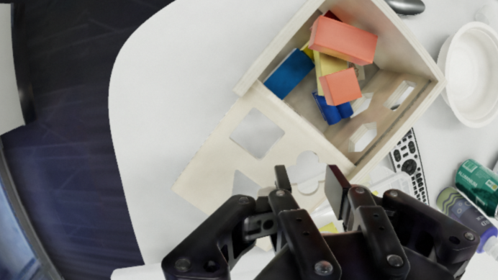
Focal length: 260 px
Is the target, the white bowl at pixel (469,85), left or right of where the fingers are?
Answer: right
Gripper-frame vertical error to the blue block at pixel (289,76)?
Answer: up 5.9cm
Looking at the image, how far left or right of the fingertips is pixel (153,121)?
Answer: left 17.8cm
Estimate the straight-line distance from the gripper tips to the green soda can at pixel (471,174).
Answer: 36.7cm
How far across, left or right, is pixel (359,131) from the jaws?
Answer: right 8.1cm
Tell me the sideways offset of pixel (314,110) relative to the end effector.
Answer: right 4.6cm
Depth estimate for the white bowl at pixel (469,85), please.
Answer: 29.3cm
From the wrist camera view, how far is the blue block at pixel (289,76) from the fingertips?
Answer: 15.0cm
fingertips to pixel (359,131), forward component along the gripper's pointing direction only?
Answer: 9.9cm
